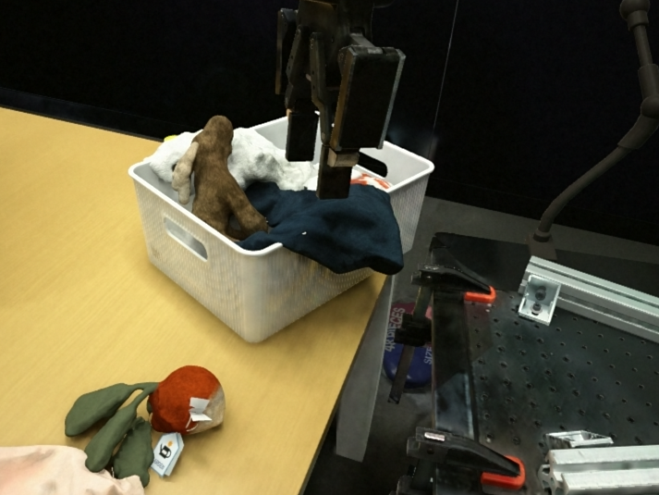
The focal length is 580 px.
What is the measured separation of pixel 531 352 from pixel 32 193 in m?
0.90

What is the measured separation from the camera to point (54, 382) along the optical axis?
706 millimetres

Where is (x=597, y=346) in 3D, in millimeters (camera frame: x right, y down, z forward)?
(321, 118, 691)

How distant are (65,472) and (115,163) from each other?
734mm

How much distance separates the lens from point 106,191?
108.3 centimetres

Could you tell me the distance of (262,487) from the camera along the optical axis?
61.1cm

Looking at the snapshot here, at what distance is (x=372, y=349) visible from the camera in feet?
4.19

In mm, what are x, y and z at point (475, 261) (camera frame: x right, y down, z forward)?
(212, 20, 836)

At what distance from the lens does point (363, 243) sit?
743mm

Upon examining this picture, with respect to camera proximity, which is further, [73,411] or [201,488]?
[73,411]

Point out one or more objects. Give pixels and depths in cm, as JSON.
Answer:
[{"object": "white storage container", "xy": [277, 282], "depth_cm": 74.1}, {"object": "red radish plush", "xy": [196, 389], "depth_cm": 62.6}, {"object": "brown plush animal", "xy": [213, 155], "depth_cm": 81.6}]

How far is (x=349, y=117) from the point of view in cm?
33.1

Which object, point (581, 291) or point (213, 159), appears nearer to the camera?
point (581, 291)

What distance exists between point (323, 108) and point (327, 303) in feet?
1.74

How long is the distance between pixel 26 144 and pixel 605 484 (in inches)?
47.56

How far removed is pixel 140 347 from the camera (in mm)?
764

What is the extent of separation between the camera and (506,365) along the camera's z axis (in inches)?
25.68

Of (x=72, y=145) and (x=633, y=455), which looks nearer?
(x=633, y=455)
